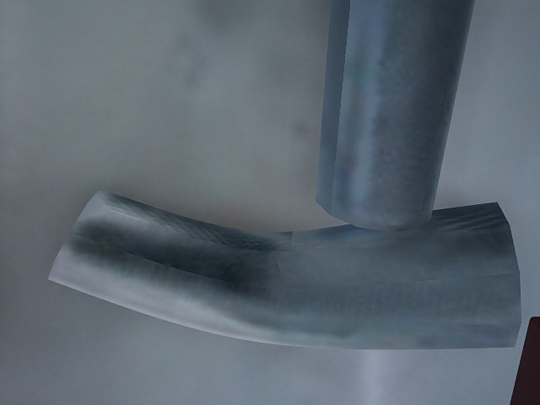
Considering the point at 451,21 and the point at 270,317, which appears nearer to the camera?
the point at 451,21

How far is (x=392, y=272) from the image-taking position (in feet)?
0.54

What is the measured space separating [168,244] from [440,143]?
2.98 inches

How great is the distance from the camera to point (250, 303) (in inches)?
6.81

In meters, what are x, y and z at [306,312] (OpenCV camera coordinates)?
(0.010, 0.029, 0.171)

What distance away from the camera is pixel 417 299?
0.16 metres

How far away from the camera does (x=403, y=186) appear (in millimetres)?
158

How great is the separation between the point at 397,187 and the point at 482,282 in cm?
3.1

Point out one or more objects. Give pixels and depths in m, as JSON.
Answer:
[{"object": "hammer", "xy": [409, 88], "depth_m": 0.146}]

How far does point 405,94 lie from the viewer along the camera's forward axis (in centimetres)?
14.7

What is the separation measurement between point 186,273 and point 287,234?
0.03m

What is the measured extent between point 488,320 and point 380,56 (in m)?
0.07

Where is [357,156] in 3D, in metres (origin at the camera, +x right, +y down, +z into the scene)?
(0.021, -0.011, 0.158)

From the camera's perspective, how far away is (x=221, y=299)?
174 millimetres

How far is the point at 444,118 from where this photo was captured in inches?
6.10

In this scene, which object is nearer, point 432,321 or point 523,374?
point 523,374

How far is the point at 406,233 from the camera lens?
171mm

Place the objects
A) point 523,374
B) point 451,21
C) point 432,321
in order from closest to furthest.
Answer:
1. point 523,374
2. point 451,21
3. point 432,321
